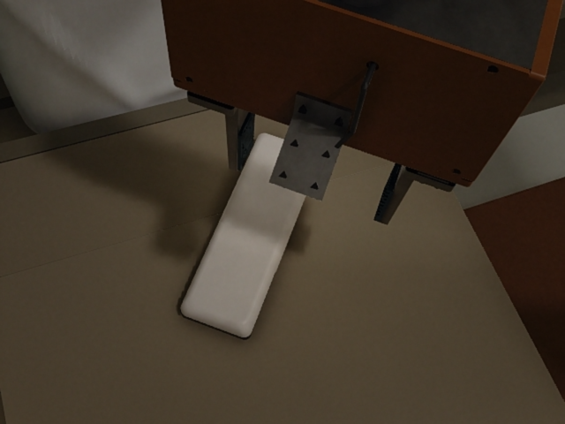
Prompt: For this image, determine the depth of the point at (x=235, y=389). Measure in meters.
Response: The depth is 0.47 meters.

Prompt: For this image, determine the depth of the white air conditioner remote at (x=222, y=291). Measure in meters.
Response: The depth is 0.48 meters.

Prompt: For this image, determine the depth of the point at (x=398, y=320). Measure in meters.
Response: The depth is 0.50 meters.

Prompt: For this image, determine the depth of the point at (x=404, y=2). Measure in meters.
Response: The depth is 0.25 meters.

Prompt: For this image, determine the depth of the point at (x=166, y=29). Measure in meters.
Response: The depth is 0.30 meters.

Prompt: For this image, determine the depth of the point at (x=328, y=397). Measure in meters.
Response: The depth is 0.47 meters.

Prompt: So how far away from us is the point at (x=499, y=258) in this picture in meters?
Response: It's about 0.64 meters away.

